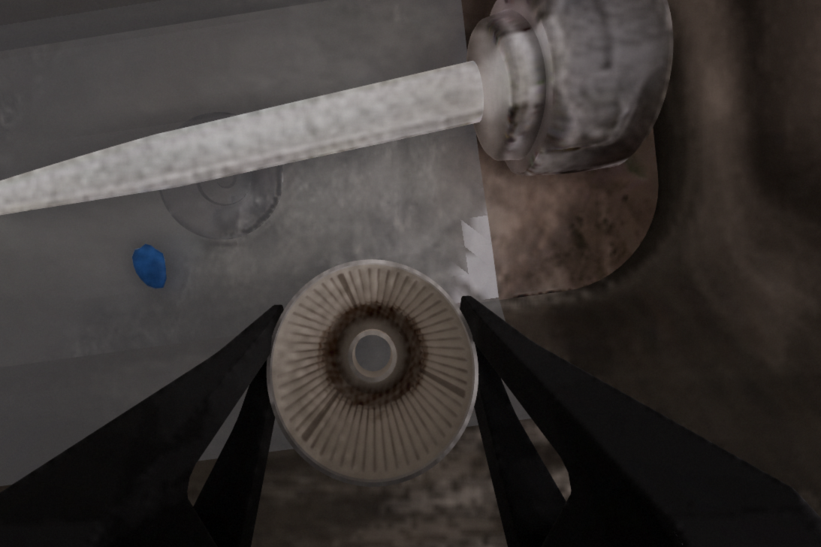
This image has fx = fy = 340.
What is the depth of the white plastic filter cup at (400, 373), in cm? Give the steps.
Actual size ≈ 6.2 cm
Endpoints: (266, 373), (478, 373)
Size in the image = 478 - 266 = 212 px
Distance from the camera = focal length * actual size / size in the image = 340 * 6.2 / 212 = 9.9 cm
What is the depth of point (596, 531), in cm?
5.0
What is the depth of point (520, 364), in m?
0.071
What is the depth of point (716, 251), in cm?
16.3
